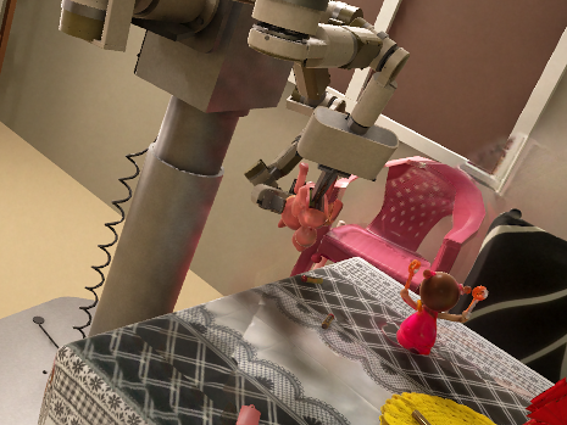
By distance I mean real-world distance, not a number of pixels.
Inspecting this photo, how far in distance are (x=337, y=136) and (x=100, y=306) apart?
2.148 feet

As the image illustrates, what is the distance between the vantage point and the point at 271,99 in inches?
54.20

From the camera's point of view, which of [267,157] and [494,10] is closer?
[494,10]

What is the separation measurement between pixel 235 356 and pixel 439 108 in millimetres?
1382

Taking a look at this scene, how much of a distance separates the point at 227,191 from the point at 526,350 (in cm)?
141.7

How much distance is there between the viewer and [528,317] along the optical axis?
173.6 centimetres

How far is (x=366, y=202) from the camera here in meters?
2.451

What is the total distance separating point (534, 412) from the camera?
40.03 inches

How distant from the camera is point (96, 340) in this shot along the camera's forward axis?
1.044 metres

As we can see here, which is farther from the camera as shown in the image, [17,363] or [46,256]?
[46,256]

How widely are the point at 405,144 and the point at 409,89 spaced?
181mm

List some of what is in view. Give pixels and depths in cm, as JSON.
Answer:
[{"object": "pink animal toy", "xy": [312, 218], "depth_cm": 125.4}, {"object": "pink dress doll toy", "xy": [423, 328], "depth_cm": 137.0}]

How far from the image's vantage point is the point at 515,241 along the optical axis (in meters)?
1.758

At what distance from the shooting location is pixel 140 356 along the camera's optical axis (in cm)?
104.9

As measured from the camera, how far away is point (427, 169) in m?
1.979

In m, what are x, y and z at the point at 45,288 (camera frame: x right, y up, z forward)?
(-0.844, -0.268, 2.454)

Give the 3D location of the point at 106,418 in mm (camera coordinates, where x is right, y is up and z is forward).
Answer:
(-246, -287, 965)

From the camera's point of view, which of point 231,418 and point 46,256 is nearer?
point 231,418
